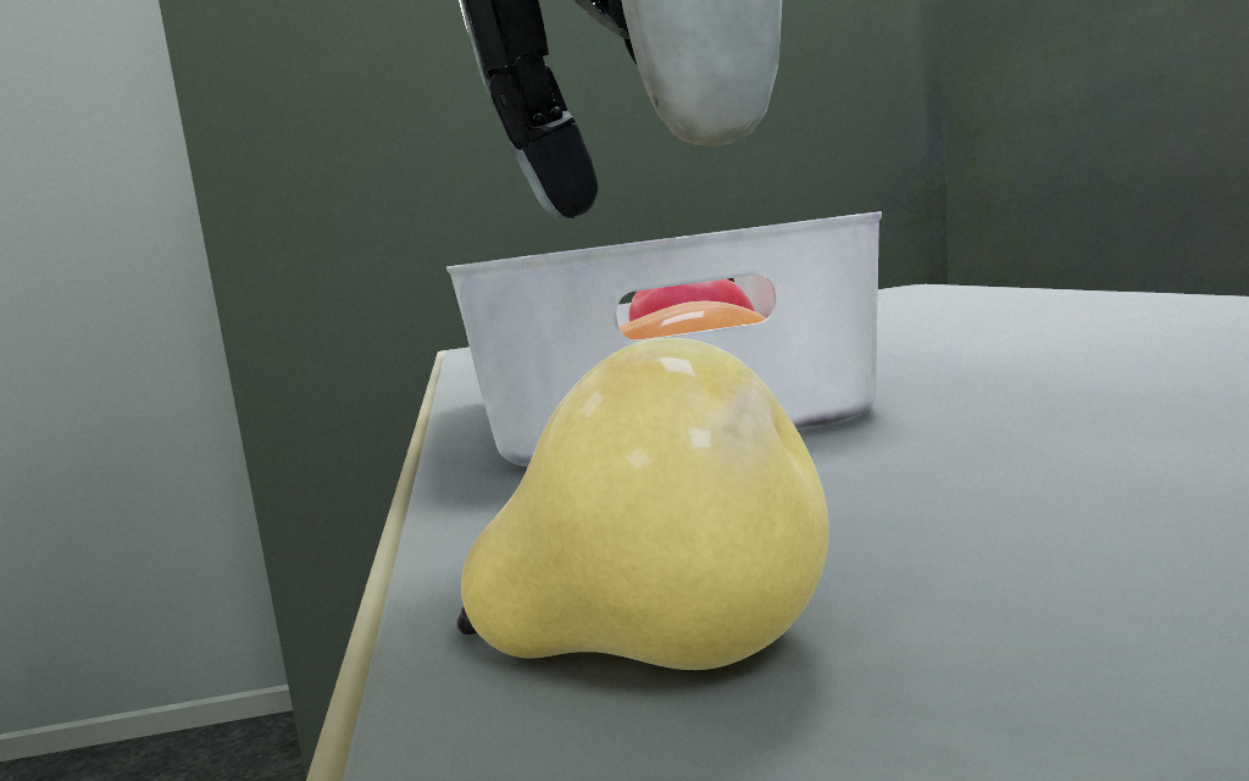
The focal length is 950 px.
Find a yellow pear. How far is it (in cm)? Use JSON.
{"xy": [667, 461], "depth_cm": 17.4}
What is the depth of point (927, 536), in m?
0.273
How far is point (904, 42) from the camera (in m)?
1.498
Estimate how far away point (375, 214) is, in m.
1.401
